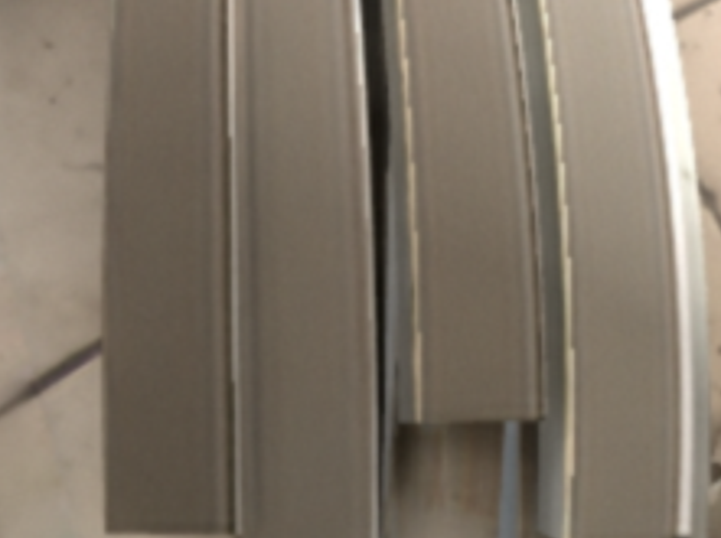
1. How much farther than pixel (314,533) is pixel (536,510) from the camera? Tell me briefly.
Roughly 2.4 centimeters farther from the camera.
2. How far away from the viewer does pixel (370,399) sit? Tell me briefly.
12.8 centimeters, roughly.
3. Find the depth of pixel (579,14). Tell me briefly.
Approximately 14.4 centimeters.
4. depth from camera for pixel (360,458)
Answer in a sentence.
I'd say 12.6 centimeters.
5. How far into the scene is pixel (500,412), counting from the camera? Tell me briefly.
Roughly 12.7 centimeters from the viewpoint.
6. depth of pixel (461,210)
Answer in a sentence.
I'd estimate 13.3 centimeters.
